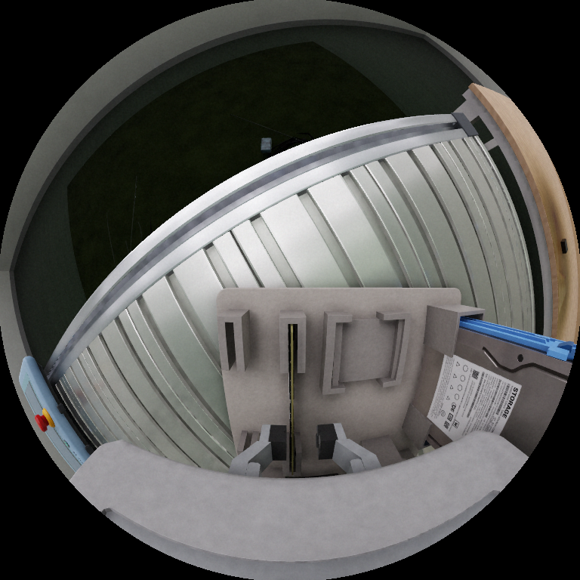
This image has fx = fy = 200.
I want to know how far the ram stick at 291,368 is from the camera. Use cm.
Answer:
10.7 cm
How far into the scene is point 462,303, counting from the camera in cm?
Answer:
14.5 cm
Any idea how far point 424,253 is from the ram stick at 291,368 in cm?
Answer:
13.9 cm
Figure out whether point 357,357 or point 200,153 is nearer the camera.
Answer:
Point 357,357
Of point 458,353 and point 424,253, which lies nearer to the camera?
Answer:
Point 458,353
